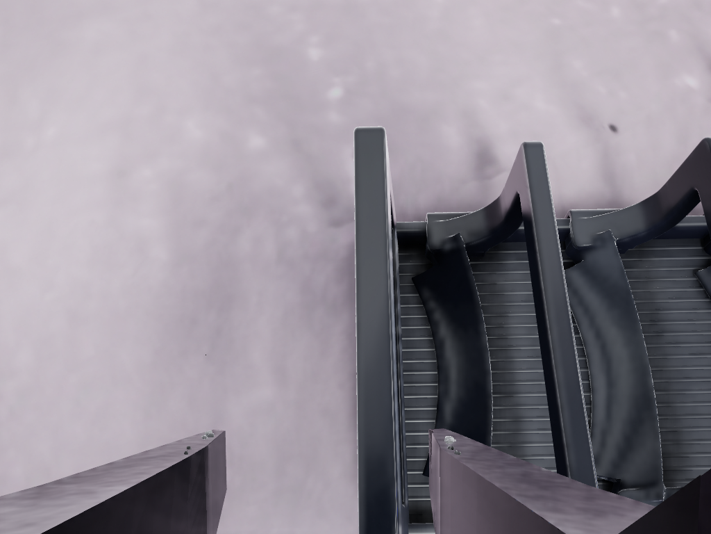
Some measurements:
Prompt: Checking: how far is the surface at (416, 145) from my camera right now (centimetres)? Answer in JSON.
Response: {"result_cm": 27.8}

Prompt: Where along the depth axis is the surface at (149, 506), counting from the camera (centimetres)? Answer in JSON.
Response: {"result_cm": 7.3}

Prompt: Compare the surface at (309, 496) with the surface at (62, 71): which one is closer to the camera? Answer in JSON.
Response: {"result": "surface at (309, 496)"}

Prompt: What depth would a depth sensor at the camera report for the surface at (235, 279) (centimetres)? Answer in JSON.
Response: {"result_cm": 25.5}

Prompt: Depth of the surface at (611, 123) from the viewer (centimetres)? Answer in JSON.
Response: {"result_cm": 28.0}

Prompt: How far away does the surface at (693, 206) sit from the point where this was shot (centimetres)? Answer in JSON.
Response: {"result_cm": 20.5}

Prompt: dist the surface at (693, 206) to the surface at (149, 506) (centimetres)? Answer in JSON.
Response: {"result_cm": 19.2}

